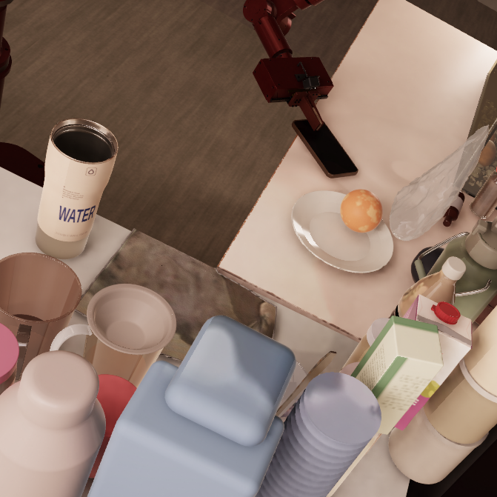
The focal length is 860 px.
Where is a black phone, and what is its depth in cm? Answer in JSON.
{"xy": [323, 151], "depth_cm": 165.2}
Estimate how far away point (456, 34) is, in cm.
222.5
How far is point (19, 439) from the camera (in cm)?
81.1
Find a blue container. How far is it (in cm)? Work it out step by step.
Location: (203, 431)
Endpoints: (114, 426), (259, 487)
Size in pixels = √((259 − 114)² + (487 − 426)²) = 157 px
Physical size ≈ 14.2 cm
Distance from the camera = focal length × physical size ÷ size in pixels = 860 × 14.2 ÷ 157 = 77.8 cm
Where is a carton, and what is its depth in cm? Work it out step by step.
Location: (404, 347)
Endpoints: (369, 348), (422, 391)
Size in pixels = √((422 − 369)² + (391 − 348)²) = 68 px
Physical size ≈ 7.9 cm
Distance from the camera = focal length × physical size ÷ size in pixels = 860 × 7.9 ÷ 68 = 99.9 cm
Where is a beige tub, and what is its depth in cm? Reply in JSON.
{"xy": [437, 460], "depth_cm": 120.4}
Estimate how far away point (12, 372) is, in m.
0.95
